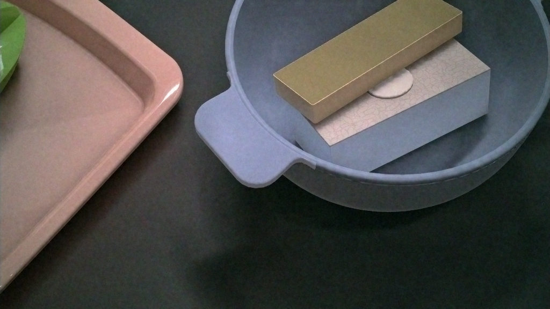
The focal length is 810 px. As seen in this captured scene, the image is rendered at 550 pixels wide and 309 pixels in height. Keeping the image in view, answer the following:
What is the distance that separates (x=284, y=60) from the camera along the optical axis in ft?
1.122

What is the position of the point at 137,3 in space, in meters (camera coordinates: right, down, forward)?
(-0.064, -0.070, 0.375)

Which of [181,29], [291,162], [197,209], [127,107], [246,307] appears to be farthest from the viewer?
[181,29]

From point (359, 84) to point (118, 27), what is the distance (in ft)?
0.369

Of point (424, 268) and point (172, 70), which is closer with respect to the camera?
point (424, 268)

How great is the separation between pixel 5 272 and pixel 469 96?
0.608ft

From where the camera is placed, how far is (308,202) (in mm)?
322

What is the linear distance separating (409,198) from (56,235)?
137mm

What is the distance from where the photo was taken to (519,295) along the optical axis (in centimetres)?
30.2

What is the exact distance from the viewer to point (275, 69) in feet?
1.109

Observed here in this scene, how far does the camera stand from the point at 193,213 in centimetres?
32.0

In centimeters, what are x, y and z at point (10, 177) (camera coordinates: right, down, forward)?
(-10.6, 0.9, 32.5)

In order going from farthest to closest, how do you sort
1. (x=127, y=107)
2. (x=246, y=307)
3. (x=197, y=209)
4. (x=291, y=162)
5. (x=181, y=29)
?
(x=181, y=29) > (x=127, y=107) > (x=197, y=209) > (x=246, y=307) > (x=291, y=162)

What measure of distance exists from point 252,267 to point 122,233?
0.173ft

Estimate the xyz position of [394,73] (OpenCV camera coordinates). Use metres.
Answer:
(0.046, -0.031, 0.314)

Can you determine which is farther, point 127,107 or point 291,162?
point 127,107

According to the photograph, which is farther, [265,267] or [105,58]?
[105,58]

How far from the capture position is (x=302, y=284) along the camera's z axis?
0.304m

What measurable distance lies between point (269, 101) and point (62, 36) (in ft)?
0.335

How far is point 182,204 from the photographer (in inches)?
12.66

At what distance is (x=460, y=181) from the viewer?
273mm

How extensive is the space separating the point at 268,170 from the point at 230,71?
42 mm

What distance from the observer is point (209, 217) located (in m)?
0.319
